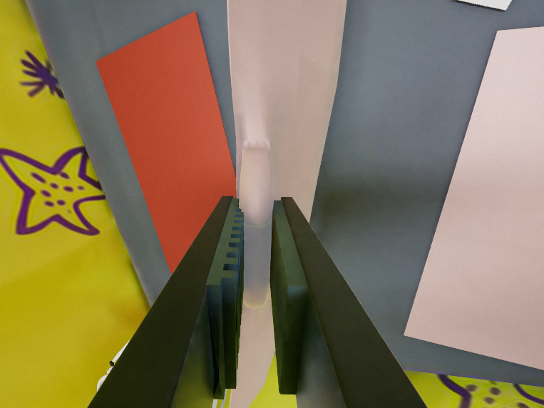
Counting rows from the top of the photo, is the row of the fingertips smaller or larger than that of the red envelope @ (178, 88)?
Larger.
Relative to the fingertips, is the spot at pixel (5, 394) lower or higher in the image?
Lower.
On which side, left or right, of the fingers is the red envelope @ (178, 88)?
Left.
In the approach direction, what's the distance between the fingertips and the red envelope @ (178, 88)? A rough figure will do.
Roughly 0.17 meters.
